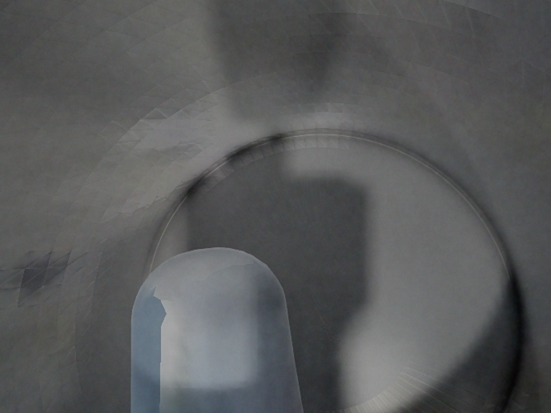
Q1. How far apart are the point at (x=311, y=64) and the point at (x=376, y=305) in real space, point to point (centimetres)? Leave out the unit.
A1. 14.9

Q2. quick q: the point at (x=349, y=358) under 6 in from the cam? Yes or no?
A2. no

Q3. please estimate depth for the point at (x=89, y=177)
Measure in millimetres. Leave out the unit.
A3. 214

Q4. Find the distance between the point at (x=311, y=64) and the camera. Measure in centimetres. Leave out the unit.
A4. 22.1

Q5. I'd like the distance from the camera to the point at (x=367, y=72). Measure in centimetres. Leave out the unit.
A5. 22.5

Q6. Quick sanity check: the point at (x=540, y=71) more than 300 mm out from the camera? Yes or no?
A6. no

